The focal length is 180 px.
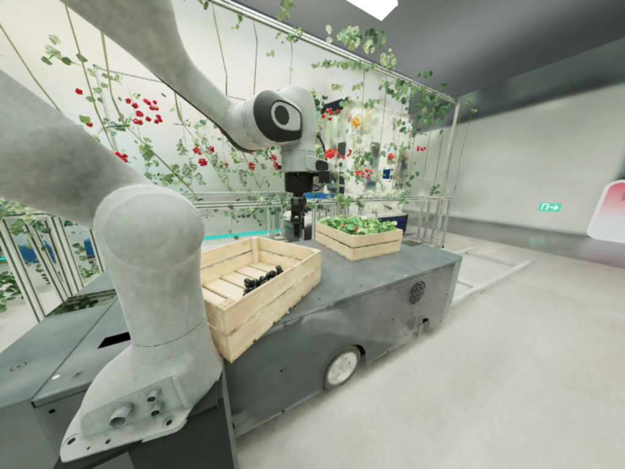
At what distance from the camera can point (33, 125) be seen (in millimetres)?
178

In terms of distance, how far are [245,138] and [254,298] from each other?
1.205 feet

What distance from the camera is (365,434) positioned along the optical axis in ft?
2.151

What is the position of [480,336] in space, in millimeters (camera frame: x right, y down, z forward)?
(1015, 616, 1099)

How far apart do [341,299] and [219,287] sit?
1.524ft

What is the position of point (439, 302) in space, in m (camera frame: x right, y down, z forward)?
(0.725, 0.388, 1.033)

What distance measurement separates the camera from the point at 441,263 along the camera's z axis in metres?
0.972

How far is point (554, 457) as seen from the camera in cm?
60.7

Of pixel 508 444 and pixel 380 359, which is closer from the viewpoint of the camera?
pixel 508 444

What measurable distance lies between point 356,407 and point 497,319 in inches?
47.29

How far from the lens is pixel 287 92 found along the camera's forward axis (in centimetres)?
37.4

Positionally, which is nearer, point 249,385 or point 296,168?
point 296,168

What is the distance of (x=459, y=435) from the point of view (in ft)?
2.152

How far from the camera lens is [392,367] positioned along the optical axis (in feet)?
2.947

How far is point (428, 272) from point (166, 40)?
3.654 ft

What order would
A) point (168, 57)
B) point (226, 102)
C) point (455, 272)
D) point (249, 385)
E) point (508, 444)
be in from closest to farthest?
point (168, 57) → point (226, 102) → point (249, 385) → point (508, 444) → point (455, 272)

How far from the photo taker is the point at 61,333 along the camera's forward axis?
48.8cm

